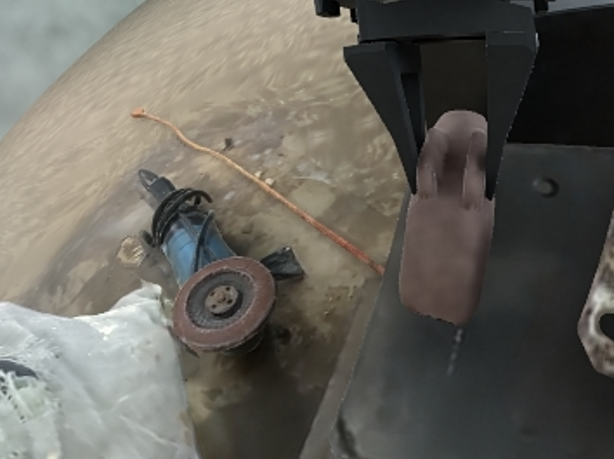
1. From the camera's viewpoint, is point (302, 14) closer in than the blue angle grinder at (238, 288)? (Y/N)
N.
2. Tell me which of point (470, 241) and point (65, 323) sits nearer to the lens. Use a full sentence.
Weighing point (470, 241) against point (65, 323) for camera distance, the nearer is point (470, 241).
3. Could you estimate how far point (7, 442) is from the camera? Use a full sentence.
The distance from the camera to point (7, 442) is 6.2 inches.
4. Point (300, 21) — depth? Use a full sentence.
Along the camera's viewing axis, point (300, 21) is 40.5 inches out.
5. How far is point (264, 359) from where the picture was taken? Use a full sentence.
The camera is separated from point (264, 359) by 17.0 inches.
